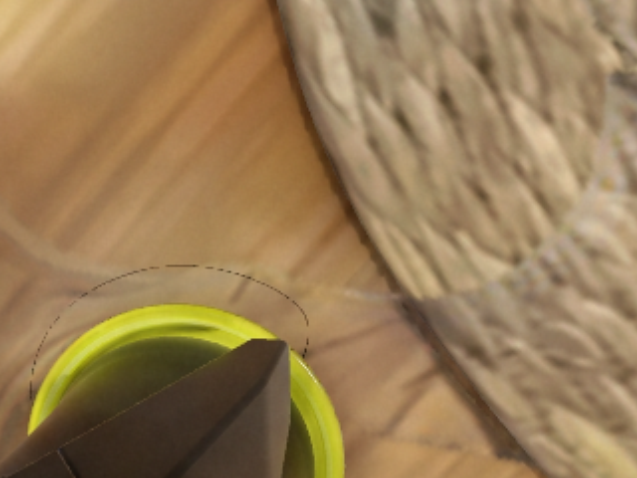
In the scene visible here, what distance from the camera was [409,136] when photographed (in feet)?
0.61

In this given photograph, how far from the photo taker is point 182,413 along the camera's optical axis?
0.09 meters

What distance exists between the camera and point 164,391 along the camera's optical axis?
9.0 cm

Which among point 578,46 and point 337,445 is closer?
point 578,46

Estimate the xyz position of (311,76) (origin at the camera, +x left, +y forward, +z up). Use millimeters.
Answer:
(1, 186, 30)

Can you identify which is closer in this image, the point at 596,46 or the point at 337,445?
the point at 596,46

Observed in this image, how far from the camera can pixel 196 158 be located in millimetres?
196

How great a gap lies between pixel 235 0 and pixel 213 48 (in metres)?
0.01

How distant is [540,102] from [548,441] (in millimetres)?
66

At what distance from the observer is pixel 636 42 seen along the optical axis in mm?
177

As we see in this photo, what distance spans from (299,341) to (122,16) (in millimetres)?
72

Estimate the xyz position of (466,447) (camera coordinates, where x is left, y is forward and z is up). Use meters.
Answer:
(-0.030, 0.201, -0.042)

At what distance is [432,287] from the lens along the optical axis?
19.0 centimetres

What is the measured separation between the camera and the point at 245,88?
0.19 meters

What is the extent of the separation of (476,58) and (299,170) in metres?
0.04

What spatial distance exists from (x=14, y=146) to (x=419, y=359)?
9.1cm

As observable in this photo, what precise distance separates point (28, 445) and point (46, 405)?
0.05 m

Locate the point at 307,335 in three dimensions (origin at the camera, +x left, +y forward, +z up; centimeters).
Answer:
(0.2, 20.1, -1.9)

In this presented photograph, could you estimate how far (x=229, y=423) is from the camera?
84 millimetres

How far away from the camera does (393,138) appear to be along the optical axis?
186 millimetres
